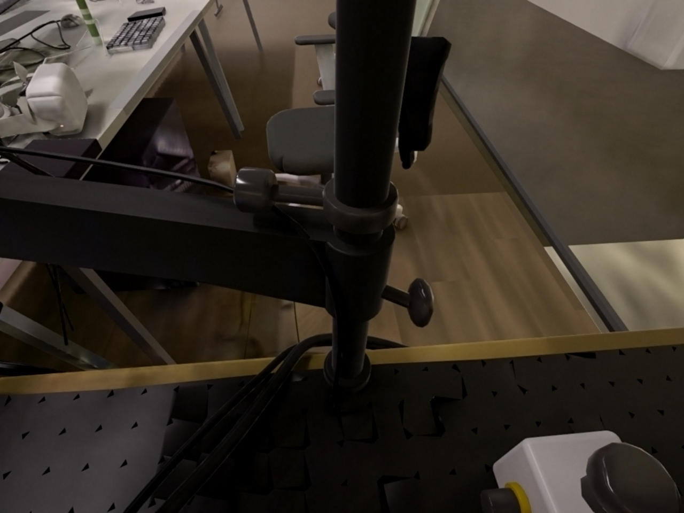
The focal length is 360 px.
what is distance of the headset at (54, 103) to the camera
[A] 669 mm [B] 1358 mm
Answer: [A] 669 mm
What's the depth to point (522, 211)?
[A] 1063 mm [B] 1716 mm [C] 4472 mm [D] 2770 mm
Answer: [B] 1716 mm
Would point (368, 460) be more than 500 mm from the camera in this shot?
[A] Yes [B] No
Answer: [B] No
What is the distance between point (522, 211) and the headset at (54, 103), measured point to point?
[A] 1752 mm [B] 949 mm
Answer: [A] 1752 mm
